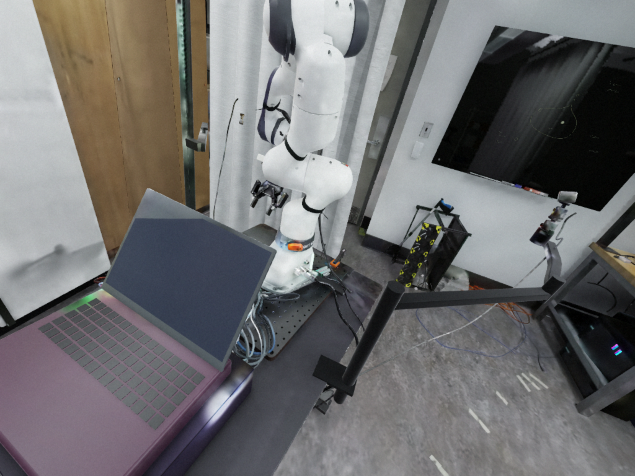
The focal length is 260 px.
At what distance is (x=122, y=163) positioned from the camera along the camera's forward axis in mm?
1621

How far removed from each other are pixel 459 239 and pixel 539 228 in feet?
4.23

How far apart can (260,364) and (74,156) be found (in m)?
1.42

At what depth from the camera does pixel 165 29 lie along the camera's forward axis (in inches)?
61.80

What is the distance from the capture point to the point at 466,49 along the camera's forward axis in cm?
172.3

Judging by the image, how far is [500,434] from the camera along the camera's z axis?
138.3cm

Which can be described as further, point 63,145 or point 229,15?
point 63,145

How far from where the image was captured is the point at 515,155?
184.0 cm

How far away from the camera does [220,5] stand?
102.6cm

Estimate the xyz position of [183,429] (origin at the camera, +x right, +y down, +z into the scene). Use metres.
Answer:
(-0.215, 0.308, 0.411)

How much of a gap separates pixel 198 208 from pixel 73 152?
3.892ft

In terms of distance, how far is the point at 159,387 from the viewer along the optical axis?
0.42 m

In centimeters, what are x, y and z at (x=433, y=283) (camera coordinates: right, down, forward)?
(101.5, 40.0, 224.0)

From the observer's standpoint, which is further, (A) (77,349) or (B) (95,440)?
(A) (77,349)

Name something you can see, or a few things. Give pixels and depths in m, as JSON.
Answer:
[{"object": "black box", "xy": [237, 388], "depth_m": 0.482}, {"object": "laptop", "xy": [155, 295], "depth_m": 0.512}]

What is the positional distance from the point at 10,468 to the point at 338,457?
46.50 inches

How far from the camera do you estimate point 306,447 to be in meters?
1.16

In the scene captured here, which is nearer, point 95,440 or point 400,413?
point 95,440
